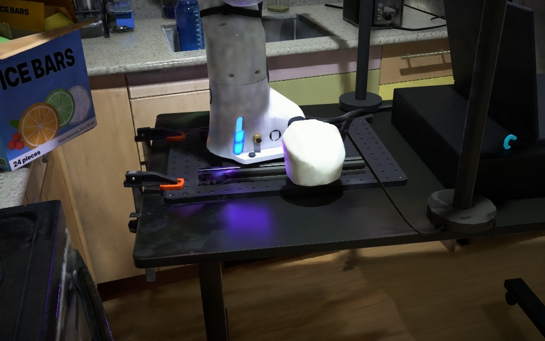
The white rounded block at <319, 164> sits 84.8 cm from the camera.
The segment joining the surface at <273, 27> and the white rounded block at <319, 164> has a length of 123.2 cm.
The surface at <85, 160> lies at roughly 150.0 cm from the camera.
